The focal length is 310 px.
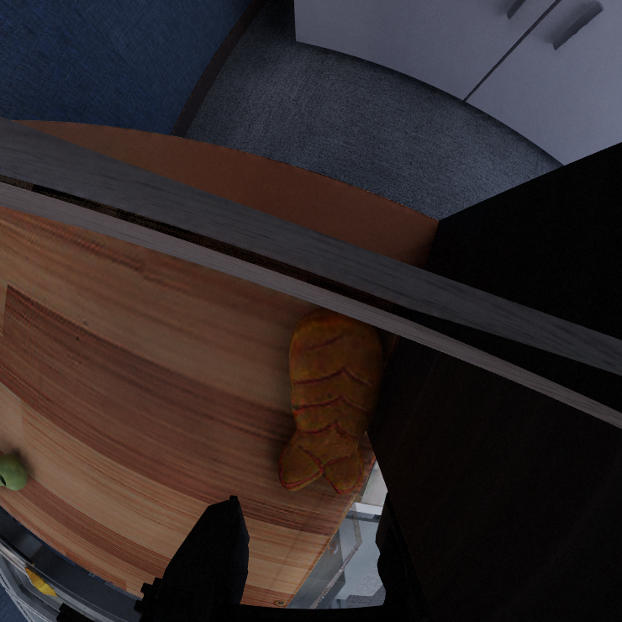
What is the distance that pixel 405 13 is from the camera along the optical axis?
37.9cm

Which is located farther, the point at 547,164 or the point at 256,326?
the point at 547,164

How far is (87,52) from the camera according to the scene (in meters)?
0.25

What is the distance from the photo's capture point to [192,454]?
0.381ft

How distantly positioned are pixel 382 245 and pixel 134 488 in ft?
0.53

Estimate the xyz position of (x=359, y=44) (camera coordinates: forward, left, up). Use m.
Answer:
(0.517, -0.108, 0.613)

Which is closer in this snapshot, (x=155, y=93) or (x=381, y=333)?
(x=381, y=333)

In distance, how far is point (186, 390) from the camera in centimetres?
11.3

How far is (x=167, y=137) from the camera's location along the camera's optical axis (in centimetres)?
10.3

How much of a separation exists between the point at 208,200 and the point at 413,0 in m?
0.67

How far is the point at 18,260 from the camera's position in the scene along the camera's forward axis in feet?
0.35

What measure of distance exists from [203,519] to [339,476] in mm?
50

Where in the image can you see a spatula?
[10,471]

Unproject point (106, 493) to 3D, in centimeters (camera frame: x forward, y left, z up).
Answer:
(11.9, 11.0, -9.8)

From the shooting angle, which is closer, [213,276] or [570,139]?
[213,276]

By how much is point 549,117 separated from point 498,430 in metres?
0.82

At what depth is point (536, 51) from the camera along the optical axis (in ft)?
1.04

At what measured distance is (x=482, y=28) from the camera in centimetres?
33.3
